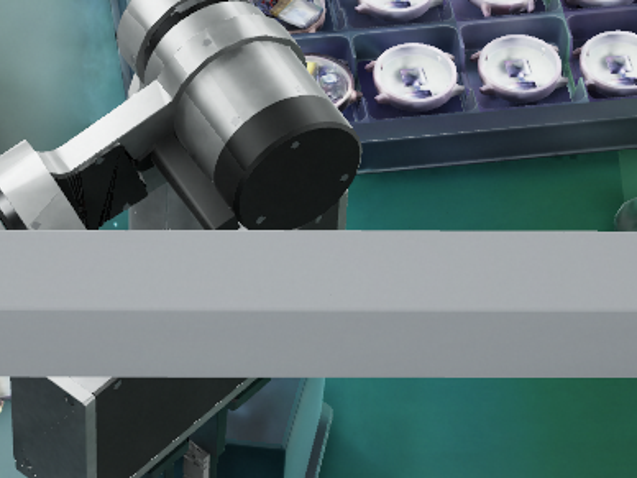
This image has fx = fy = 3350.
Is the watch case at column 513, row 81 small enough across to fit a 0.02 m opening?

no

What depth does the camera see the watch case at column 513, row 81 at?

1.82 m

